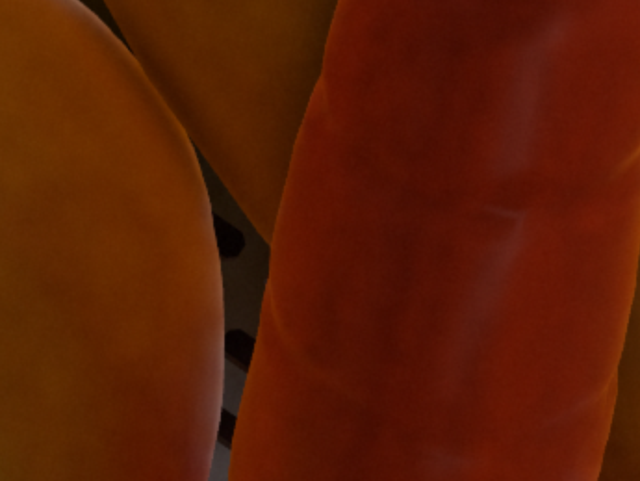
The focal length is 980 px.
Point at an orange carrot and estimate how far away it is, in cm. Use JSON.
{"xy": [368, 383], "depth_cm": 3.5}
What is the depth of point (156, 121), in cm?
6.0
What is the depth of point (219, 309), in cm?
6.1
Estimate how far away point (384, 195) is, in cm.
3.1
